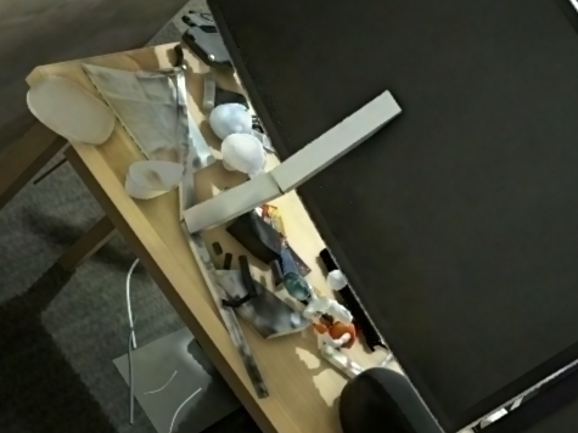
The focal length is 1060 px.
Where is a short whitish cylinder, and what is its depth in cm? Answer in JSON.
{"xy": [149, 184], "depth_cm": 121.1}
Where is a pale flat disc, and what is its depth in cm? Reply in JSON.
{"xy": [56, 102], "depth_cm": 122.9}
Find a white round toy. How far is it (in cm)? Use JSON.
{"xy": [253, 156], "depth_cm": 138.7}
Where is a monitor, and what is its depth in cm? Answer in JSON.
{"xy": [478, 50], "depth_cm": 116.8}
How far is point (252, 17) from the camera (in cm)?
137.5
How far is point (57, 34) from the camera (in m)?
1.562
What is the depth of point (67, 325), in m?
2.104
